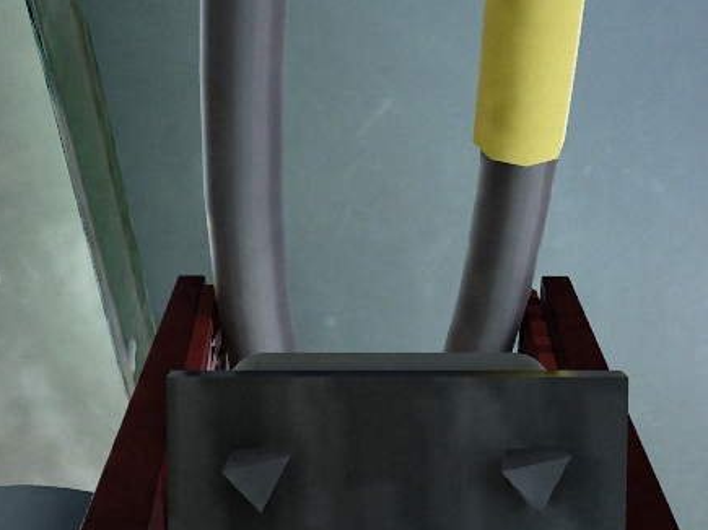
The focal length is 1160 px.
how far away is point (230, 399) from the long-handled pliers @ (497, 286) About 89 millimeters.
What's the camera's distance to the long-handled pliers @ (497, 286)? About 153 millimeters.
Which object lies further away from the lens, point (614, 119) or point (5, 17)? Point (614, 119).
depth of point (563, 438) About 68 millimeters.
